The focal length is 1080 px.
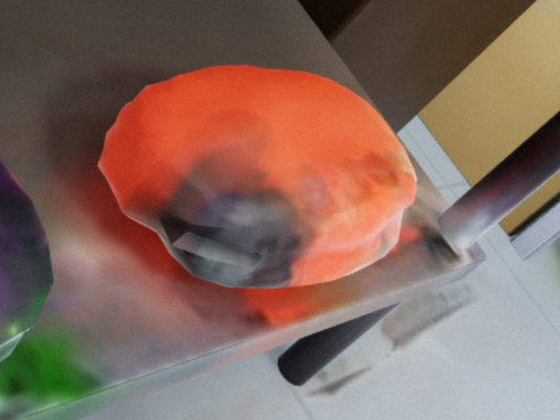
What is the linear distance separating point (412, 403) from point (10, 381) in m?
0.71

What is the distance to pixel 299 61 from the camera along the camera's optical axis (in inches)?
38.44

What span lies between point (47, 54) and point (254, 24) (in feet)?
0.90

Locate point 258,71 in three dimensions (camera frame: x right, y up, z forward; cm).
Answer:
(-1.4, 9.0, 71.1)

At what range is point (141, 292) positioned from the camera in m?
0.64

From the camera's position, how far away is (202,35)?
888mm

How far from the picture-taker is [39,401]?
0.54 m

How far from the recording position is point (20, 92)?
2.247ft

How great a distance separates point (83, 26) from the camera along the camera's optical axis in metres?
0.78

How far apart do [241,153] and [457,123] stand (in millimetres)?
1069

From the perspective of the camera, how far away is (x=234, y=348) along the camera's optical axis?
670 mm

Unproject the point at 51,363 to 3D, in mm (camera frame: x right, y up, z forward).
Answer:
(-116, -78, 559)

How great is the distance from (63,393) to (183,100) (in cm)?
18.8

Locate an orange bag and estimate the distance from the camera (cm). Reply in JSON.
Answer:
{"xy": [250, 186], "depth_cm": 62.3}

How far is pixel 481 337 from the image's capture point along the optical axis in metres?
1.37
